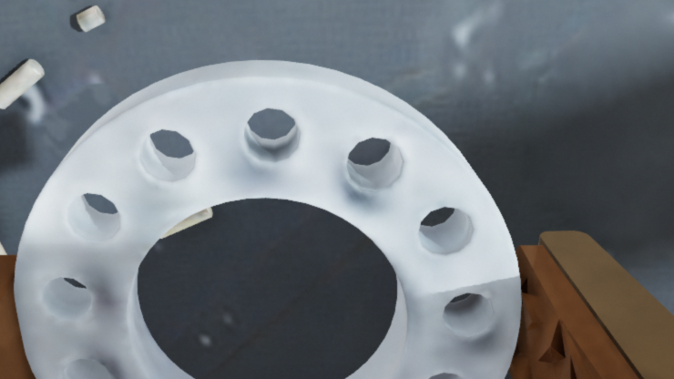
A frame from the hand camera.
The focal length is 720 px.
Input: What is the distance between the camera and the surface at 379,354? (Unit: centimetres)
Output: 7.0 centimeters
Input: Can you tell how far the surface at 150,20 is from the camera? (Unit: centimetres)
Output: 16.2 centimeters
Input: Need to know if the surface at 445,238 is further from the camera than the surface at 10,53.
Output: No
